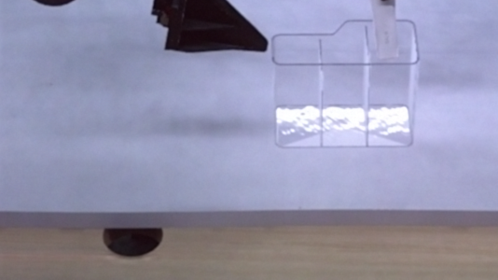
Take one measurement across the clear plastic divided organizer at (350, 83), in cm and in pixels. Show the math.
Real size ~ 12.8 cm
Edges: (272, 84), (417, 83)
Apparent size = sqrt((417 - 272)**2 + (84 - 83)**2) = 145 px
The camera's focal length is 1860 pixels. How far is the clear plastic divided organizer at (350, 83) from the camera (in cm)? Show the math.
Distance from the camera = focal length * real size / apparent size = 1860 * 12.8 / 145 = 164.2 cm
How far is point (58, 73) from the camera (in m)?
1.749
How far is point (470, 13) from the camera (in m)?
1.843
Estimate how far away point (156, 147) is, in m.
1.673
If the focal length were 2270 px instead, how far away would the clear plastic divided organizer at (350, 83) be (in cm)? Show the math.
Distance from the camera = focal length * real size / apparent size = 2270 * 12.8 / 145 = 200.4 cm
